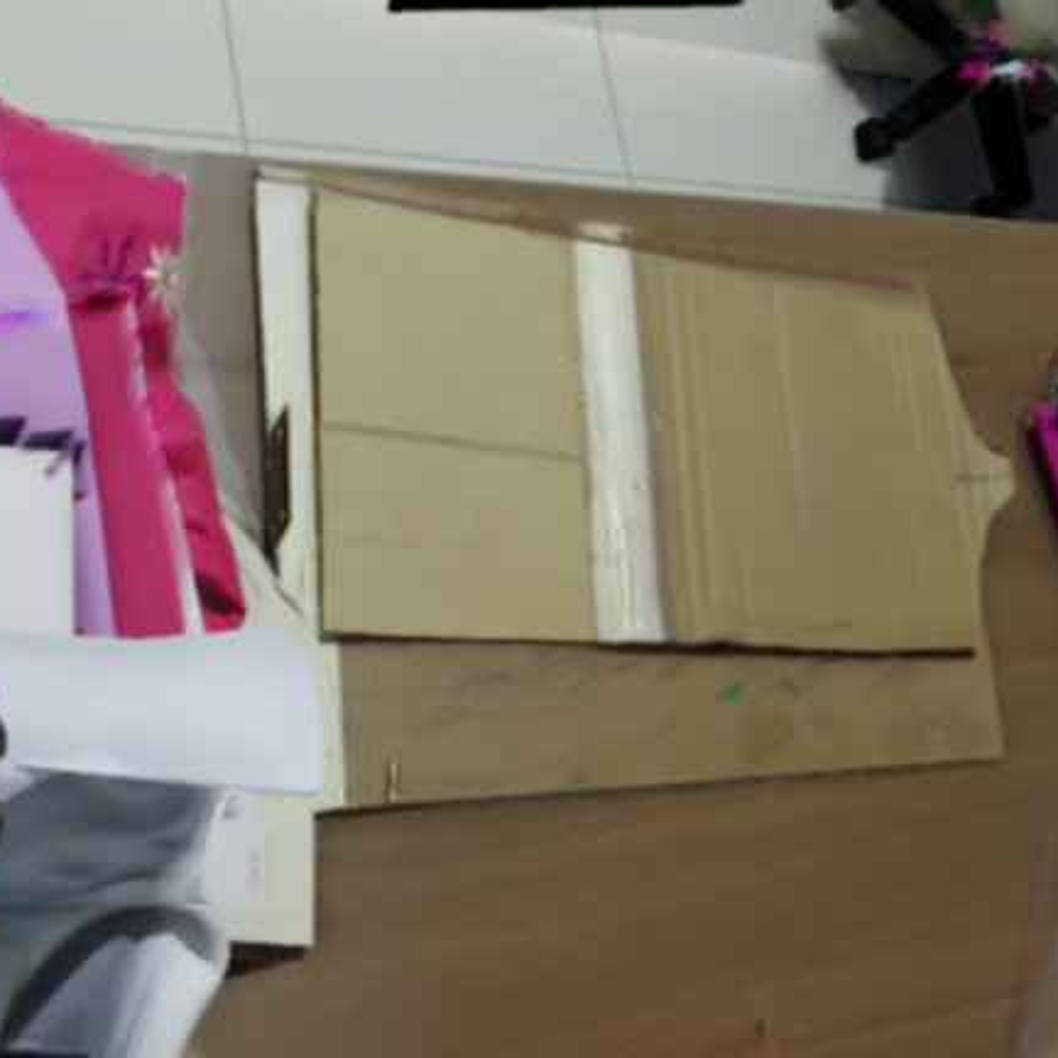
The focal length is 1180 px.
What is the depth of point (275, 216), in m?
0.48
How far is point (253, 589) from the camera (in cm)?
44.2
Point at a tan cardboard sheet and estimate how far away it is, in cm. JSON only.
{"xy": [535, 358], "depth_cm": 52.3}
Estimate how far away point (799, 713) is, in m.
0.56
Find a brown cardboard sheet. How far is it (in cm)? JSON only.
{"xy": [662, 694], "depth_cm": 52.2}
